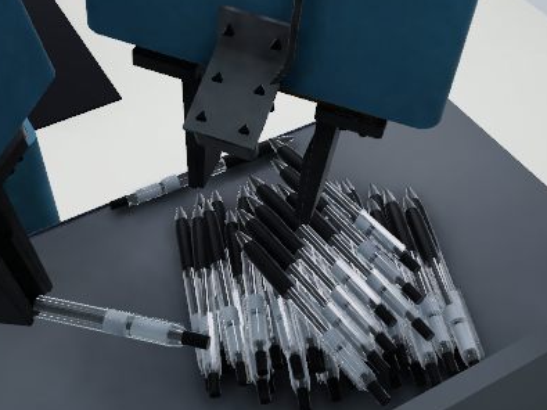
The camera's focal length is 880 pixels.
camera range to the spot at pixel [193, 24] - 317 mm
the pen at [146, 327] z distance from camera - 396 mm
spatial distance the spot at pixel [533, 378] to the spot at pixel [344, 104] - 131 mm
